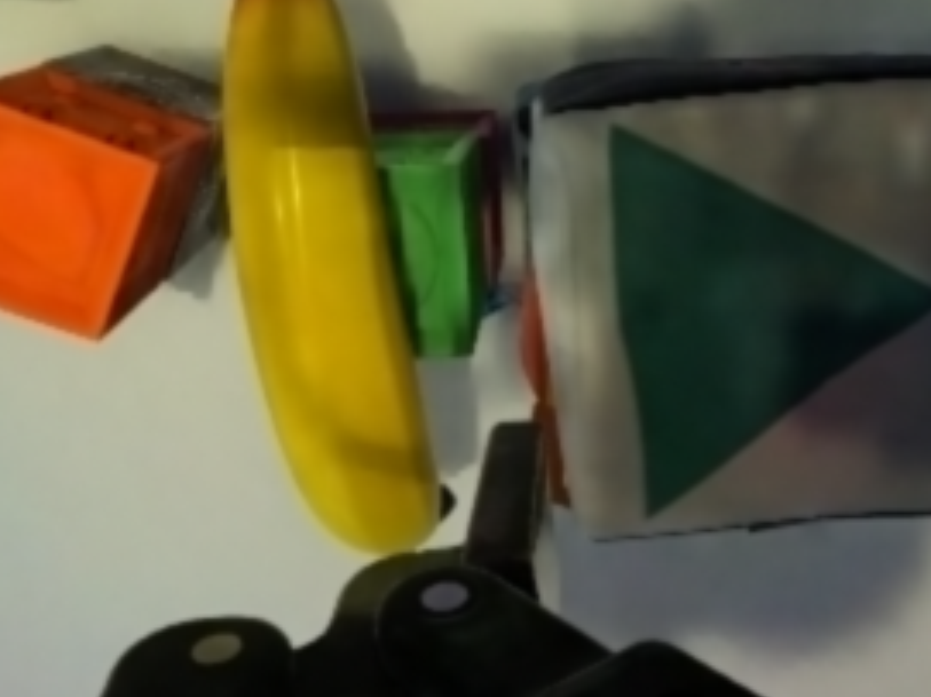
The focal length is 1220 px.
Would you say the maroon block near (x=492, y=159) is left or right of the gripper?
Left.

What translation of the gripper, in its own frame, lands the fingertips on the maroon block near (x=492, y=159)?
Left 74 mm / down 19 mm / forward 265 mm.

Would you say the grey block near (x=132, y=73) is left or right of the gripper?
Left.

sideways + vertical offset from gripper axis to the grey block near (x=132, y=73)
Left 191 mm / up 14 mm.

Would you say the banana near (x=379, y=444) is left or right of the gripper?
Left.

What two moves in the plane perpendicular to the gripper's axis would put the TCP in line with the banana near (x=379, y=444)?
Left 93 mm / down 64 mm.

